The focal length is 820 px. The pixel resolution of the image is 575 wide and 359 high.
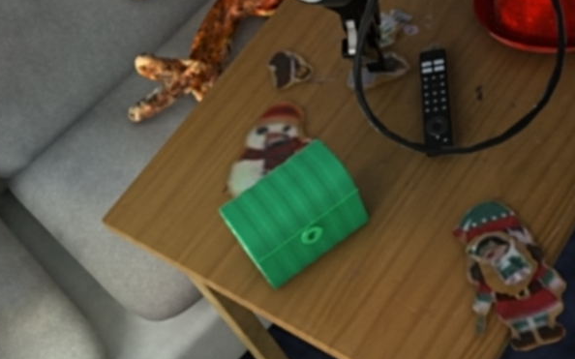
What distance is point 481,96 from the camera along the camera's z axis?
0.942 metres

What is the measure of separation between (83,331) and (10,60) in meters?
0.579

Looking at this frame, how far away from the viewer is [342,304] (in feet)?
2.764

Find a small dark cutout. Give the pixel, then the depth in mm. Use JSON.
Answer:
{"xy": [285, 73], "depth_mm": 1060}

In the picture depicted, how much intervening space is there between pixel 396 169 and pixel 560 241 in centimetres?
19.7

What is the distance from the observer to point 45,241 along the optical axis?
1.917 m

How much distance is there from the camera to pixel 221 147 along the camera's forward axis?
1023 millimetres

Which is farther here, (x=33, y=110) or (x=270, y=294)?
(x=33, y=110)

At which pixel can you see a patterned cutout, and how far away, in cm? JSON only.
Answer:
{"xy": [535, 311], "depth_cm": 77.2}

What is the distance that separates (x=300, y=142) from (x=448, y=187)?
19.3cm

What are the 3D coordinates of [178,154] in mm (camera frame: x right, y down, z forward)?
(-138, -32, 1039)

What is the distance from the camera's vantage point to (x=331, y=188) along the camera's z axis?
2.710 ft

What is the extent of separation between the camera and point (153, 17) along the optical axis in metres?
1.845

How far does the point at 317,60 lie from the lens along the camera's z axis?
1.059 meters

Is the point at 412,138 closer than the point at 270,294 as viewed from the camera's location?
No

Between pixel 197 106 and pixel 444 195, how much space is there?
1.199 feet

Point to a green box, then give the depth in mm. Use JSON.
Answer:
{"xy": [296, 223], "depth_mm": 826}

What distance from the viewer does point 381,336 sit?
808mm

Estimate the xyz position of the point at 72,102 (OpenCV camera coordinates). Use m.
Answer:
(-0.474, -0.170, 1.806)

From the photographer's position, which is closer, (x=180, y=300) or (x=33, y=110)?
(x=180, y=300)
